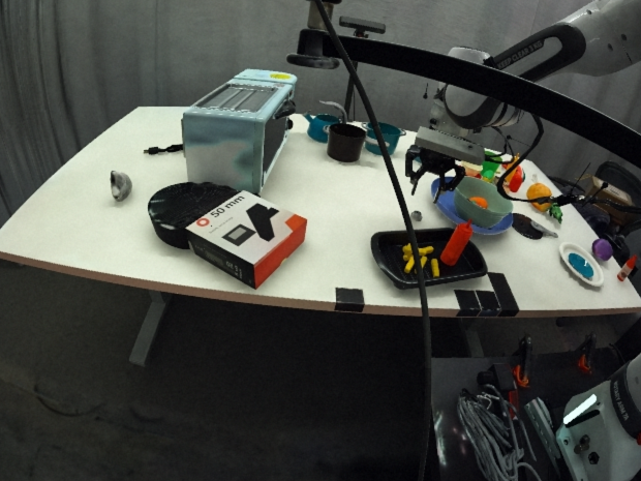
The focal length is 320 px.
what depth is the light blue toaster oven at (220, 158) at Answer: ~65.1 centimetres
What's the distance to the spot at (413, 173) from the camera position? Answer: ~69.1 centimetres
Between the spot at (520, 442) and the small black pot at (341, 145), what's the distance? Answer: ~82.7 centimetres
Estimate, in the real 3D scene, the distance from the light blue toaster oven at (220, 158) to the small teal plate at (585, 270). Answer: ~100.6 centimetres
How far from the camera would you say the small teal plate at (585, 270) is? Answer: ~69.7 centimetres
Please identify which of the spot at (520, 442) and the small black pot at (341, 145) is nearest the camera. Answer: the spot at (520, 442)
